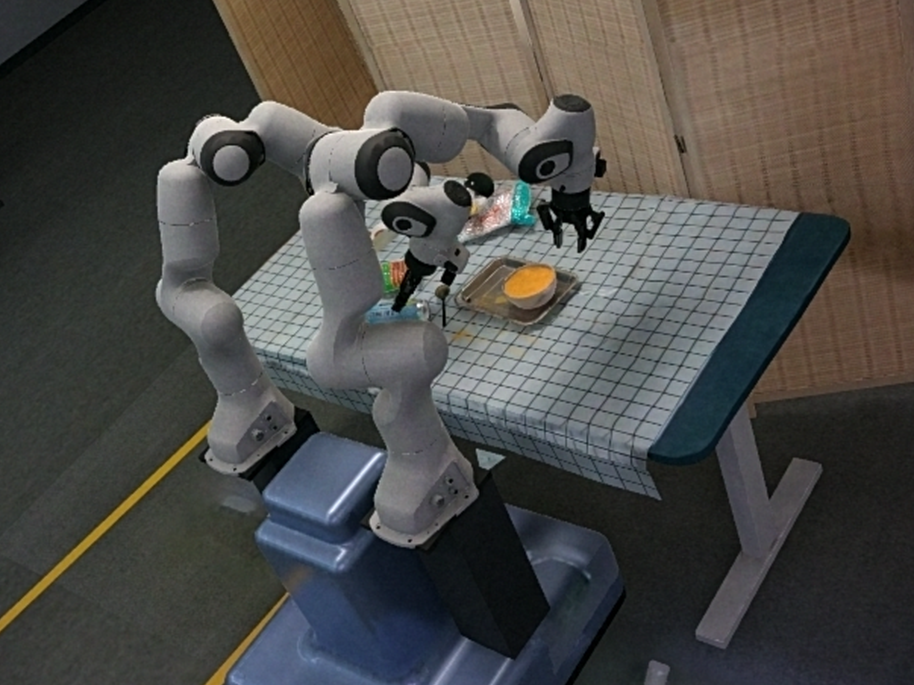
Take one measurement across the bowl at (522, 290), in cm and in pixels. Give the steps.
True size ≈ 11.6 cm
Edges: (507, 297), (555, 273)
Size in pixels = √((555 − 507)² + (297 − 273)²) = 54 px
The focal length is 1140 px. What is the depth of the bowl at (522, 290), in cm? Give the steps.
Distance from the camera = focal length × true size / size in pixels = 1140 × 11.6 / 54 = 244.9 cm
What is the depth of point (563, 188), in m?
2.13
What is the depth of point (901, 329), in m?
2.75
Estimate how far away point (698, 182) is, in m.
2.57
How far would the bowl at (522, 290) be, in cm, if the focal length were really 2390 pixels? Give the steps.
Distance from the camera = focal length × true size / size in pixels = 2390 × 11.6 / 54 = 513.4 cm
